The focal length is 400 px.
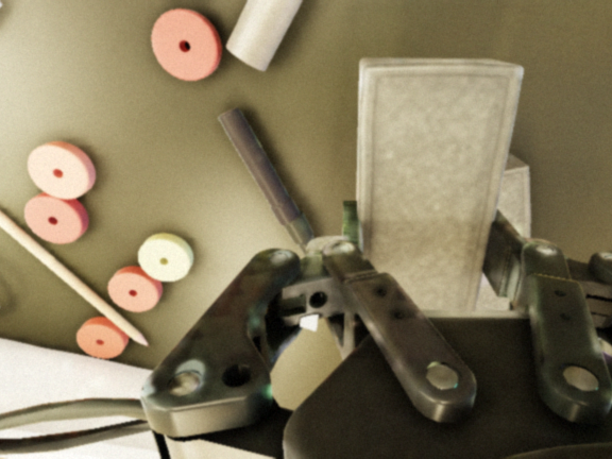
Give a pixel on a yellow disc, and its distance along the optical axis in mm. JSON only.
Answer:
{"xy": [171, 265], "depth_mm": 303}

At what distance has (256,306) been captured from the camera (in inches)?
3.92

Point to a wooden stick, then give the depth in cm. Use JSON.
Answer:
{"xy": [105, 309], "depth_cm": 33.1}

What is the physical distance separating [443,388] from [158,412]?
0.169 ft

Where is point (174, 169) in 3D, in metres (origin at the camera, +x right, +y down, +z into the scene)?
(-0.087, -0.041, 0.280)

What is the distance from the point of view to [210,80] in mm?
251

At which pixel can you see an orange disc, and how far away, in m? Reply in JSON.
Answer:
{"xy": [58, 173], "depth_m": 0.278}

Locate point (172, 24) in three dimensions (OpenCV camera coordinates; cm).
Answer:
(-7.2, -11.3, 22.8)

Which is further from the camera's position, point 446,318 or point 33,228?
point 33,228

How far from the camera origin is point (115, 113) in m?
0.264

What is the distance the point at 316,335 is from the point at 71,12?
0.277m

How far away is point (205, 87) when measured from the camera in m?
0.253

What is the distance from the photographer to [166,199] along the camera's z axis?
0.291 m

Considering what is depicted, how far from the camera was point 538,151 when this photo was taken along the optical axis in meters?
0.259

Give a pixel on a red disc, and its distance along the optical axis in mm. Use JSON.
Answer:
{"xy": [140, 288], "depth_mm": 314}

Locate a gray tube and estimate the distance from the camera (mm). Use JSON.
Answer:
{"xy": [273, 17], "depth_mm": 211}

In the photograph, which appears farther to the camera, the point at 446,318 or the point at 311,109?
the point at 311,109

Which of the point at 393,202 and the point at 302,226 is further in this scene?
the point at 302,226

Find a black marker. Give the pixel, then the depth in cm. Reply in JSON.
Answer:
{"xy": [283, 205], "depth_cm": 27.0}

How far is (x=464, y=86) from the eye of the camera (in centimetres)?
12.1

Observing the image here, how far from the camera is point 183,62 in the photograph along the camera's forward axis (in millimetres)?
237

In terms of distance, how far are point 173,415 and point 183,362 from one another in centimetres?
1.1

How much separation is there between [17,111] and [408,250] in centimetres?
26.0
